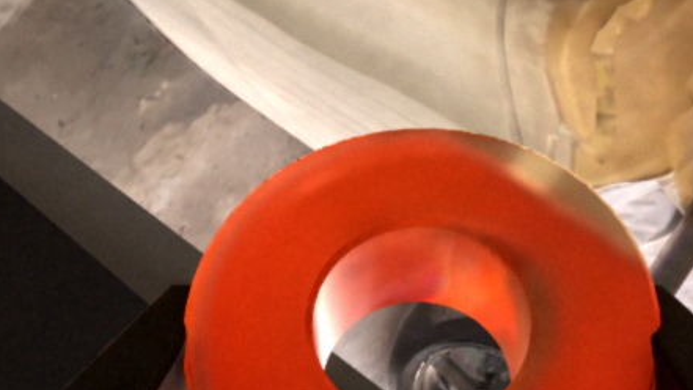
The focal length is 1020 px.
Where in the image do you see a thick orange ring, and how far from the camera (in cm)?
[571, 253], 11.5 cm

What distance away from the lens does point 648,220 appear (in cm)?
63.2

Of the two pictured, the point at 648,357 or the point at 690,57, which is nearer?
the point at 648,357

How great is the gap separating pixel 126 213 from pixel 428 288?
0.788 metres

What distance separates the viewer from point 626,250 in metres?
0.115

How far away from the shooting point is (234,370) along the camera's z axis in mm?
111

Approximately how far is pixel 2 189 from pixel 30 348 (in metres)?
0.136

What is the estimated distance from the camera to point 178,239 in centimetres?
88.5

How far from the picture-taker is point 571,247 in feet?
0.379

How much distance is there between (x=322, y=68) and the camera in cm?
78.4

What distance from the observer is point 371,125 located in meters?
0.808

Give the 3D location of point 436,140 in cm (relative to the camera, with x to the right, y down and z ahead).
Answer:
(1.1, -0.7, 12.4)

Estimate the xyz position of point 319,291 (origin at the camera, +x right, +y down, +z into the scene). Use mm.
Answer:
(-3, 11, 116)

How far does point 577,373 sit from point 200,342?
4.1 cm

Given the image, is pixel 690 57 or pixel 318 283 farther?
pixel 690 57

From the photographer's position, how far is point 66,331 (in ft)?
2.464

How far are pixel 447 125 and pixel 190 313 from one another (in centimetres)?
58.0

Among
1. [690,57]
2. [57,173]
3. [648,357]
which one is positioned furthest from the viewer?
[57,173]
